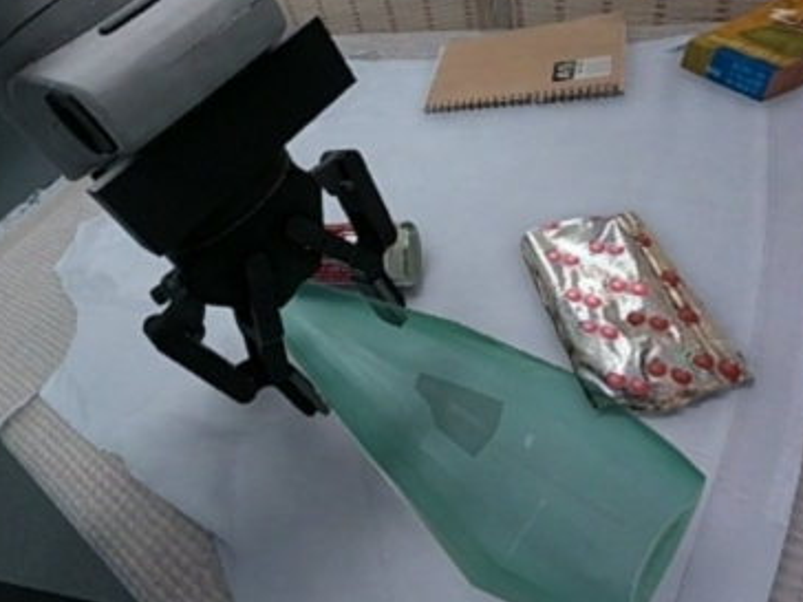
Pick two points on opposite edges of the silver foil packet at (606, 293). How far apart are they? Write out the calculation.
Actual size ~ 15.3 cm
Edges: (554, 222), (686, 401)
Apparent size = sqrt((686 - 554)**2 + (401 - 222)**2) = 222 px
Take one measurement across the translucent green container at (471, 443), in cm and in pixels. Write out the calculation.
Actual size ~ 8.4 cm
Edges: (428, 532), (517, 348)
Apparent size = sqrt((517 - 428)**2 + (532 - 348)**2) = 204 px
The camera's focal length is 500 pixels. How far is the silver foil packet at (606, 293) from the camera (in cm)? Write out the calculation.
Depth = focal length * actual size / apparent size = 500 * 15.3 / 222 = 34.5 cm
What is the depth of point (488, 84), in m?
0.568
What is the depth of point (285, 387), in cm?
25.6
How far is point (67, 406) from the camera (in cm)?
46.9
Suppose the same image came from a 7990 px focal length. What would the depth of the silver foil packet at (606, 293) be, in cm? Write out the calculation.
Depth = focal length * actual size / apparent size = 7990 * 15.3 / 222 = 550.7 cm
